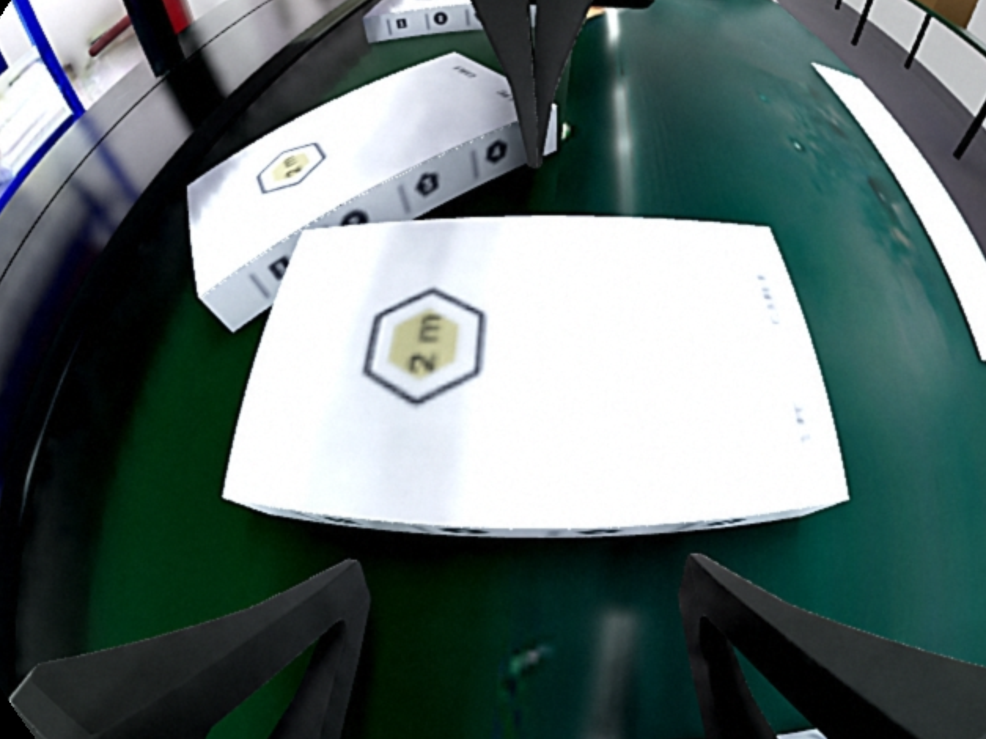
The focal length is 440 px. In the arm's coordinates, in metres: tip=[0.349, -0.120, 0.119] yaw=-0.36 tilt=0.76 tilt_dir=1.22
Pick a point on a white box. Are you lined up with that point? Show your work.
White box: pixel (565, 408)
Where the gripper would land if it went straight down: (526, 583)
Gap right in the image: about 0.012 m
Gap up in the image: about 0.048 m
Image right, in the arm's axes = (cos(yaw), sin(yaw)) = (cos(-0.36), sin(-0.36)) = (0.936, -0.352)
Image up, in the arm's axes = (-sin(yaw), cos(yaw)) = (0.352, 0.936)
Move = gap right * image right + gap up * image up = 0.012 * (0.936, -0.352) + 0.048 * (0.352, 0.936) = (0.028, 0.041) m
Target = tip + move = (0.349, -0.120) + (0.028, 0.041) = (0.377, -0.079) m
Distance to move = sqrt(0.028^2 + 0.041^2) = 0.050 m
Lined up (within 0.02 m)? 0.050 >= 0.02, so no
